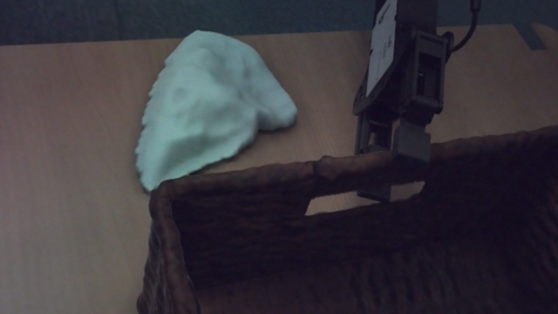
point-to-point distance the pale mint cloth at column 229, row 97–the point at column 534, row 29	348 mm
shallower of the point at column 91, row 275 and the pale mint cloth at column 229, row 97	The point at column 91, row 275
the point at column 534, row 29 observed depth	688 mm
Euclidean the point at column 145, row 98–the point at column 233, row 58	75 mm
the point at column 83, row 221 depth estimate	453 mm
nearer item, the point at column 351, row 223 vs the point at column 233, row 58	The point at column 351, row 223
